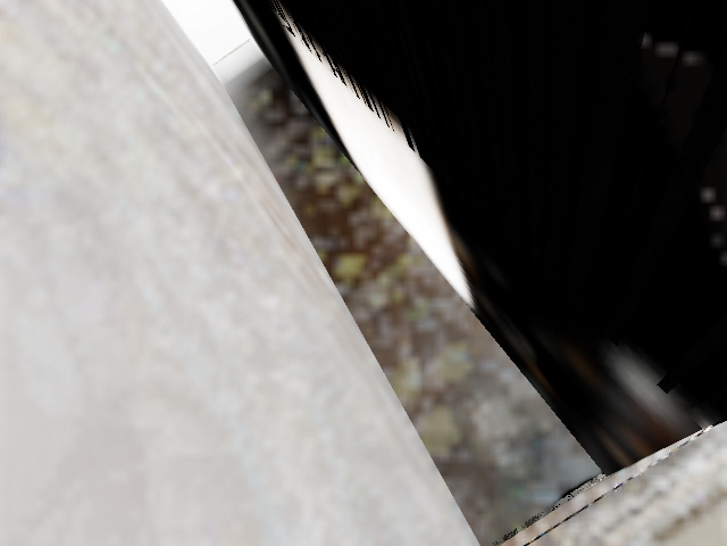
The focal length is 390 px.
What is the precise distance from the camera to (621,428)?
2.482ft

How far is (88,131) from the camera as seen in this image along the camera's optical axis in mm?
472

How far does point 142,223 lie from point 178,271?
68 millimetres

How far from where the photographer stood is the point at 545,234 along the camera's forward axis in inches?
21.66

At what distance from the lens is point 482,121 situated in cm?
51.7

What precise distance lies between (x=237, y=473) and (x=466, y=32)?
1.627ft

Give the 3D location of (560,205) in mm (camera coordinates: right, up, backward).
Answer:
(236, 81, -467)

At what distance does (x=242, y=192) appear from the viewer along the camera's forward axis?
3.735 feet

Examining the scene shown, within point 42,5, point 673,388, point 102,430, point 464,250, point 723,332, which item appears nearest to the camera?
point 102,430

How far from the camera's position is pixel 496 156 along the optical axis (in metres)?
0.540

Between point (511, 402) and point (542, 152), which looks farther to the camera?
point (511, 402)

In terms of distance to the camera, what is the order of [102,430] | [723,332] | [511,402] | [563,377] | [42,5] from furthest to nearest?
1. [511,402]
2. [563,377]
3. [42,5]
4. [723,332]
5. [102,430]

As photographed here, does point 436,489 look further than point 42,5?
Yes

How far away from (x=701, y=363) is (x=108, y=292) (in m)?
0.573

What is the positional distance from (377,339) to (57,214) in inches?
53.96

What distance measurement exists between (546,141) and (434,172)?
449 millimetres

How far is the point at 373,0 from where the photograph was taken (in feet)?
1.967

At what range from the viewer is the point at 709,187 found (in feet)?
0.901

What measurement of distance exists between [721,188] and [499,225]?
0.429 meters

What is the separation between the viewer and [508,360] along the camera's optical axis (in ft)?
4.584

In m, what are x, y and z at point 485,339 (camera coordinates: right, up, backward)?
(0.457, -0.249, -1.462)

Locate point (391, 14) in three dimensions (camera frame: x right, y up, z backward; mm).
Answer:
(41, 377, -571)
